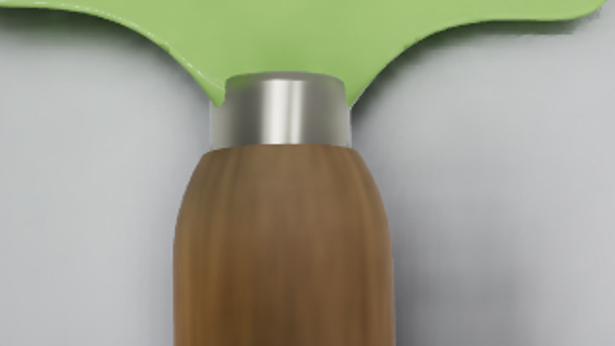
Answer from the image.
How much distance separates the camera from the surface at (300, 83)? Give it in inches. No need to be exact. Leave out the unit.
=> 5
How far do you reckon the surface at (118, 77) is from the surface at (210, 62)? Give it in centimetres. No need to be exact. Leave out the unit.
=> 2
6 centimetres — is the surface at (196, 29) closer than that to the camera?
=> No
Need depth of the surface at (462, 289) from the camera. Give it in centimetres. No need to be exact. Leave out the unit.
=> 15
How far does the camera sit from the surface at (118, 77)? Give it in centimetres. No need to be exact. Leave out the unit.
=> 15
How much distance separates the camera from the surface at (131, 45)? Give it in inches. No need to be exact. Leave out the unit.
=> 6
